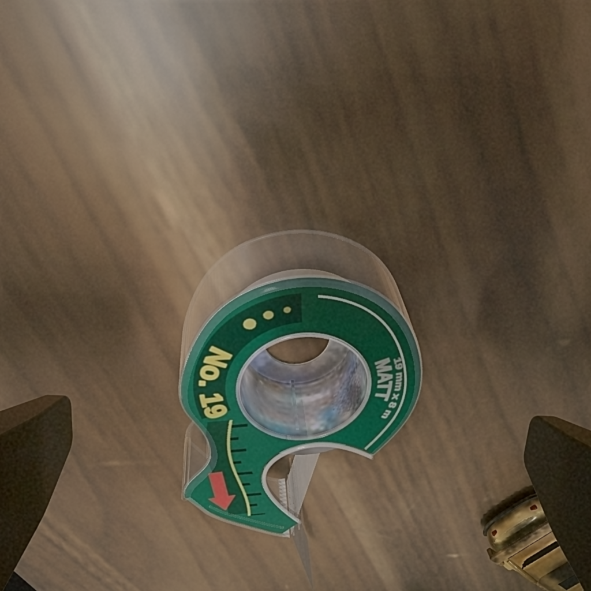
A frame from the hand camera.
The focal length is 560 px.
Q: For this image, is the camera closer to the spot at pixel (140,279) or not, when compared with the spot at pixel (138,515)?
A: yes
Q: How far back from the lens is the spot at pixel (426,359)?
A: Around 0.156 meters.
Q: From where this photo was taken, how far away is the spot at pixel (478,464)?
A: Roughly 0.179 meters from the viewpoint.
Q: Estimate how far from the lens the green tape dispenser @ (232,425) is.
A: The camera is 0.132 meters from the green tape dispenser @ (232,425).
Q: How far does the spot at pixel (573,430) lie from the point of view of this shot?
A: 0.098 meters from the camera.
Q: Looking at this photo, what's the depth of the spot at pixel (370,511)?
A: I'd say 0.186 meters.
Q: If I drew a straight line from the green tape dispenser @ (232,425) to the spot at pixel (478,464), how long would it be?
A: Approximately 0.090 meters.
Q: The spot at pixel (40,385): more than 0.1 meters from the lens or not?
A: yes
